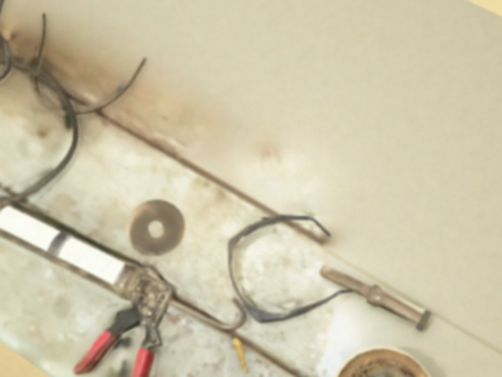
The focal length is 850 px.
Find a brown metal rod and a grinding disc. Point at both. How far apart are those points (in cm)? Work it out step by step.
Brown metal rod: pixel (414, 313), depth ≈ 120.4 cm
Grinding disc: pixel (161, 208), depth ≈ 130.9 cm
Offset across the image ≈ 39.8 cm
Depth offset = 130.9 - 120.4 = 10.5 cm
Total distance = √(offset across the image² + depth offset²) = √(39.8² + 10.5²) = 41.2 cm
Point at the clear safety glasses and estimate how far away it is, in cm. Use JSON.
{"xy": [235, 255], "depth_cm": 125.8}
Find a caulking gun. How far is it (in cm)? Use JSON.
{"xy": [153, 291], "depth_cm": 122.1}
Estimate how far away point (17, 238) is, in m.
1.264
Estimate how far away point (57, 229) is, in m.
1.259
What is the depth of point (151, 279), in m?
1.234
